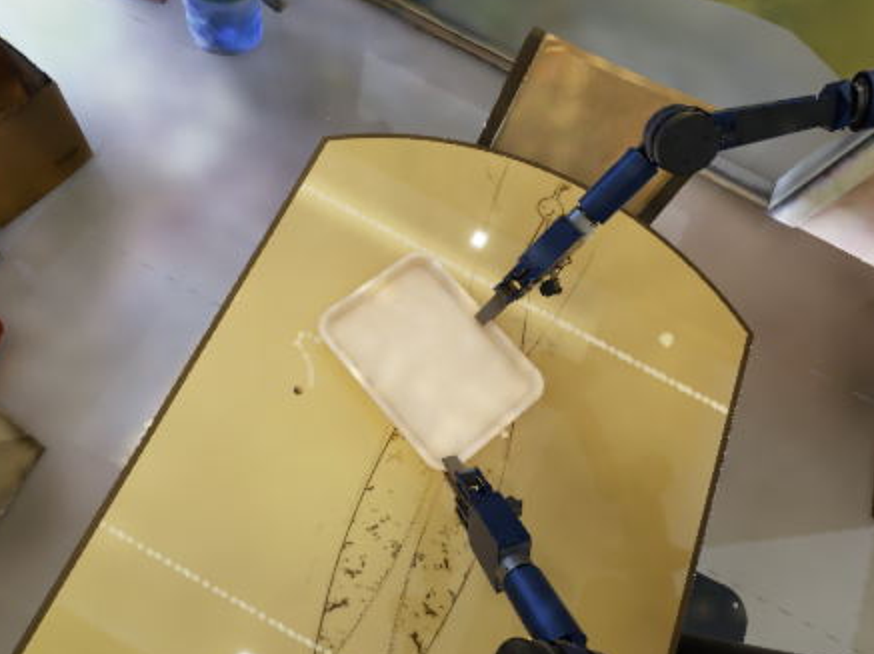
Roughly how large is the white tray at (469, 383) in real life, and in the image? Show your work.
Real size ≈ 30.3 cm
Edge pixels: (369, 282), (497, 433)
Size in the image = √((497 − 369)² + (433 − 282)²) = 198 px
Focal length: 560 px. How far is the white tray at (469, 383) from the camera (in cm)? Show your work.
Depth = focal length × real size / size in the image = 560 × 30.3 / 198 = 85.7 cm
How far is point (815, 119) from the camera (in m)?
0.601
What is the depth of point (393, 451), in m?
0.862
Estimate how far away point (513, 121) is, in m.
1.087
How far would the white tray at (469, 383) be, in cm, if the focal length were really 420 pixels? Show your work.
Depth = focal length × real size / size in the image = 420 × 30.3 / 198 = 64.3 cm
